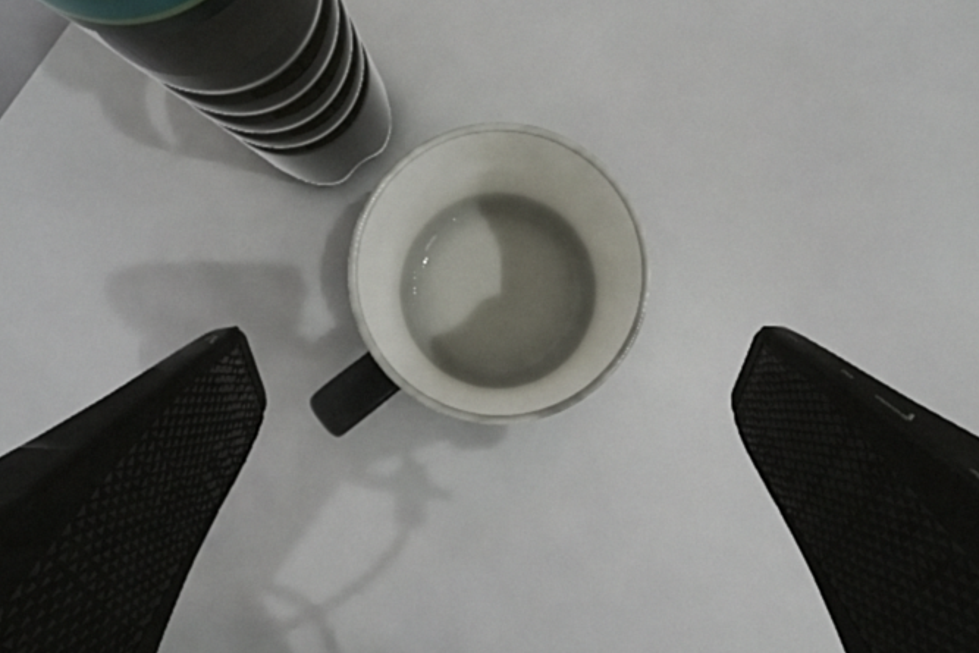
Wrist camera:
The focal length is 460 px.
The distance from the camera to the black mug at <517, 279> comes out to 20.9 cm.
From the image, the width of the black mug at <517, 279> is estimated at 8.3 cm.
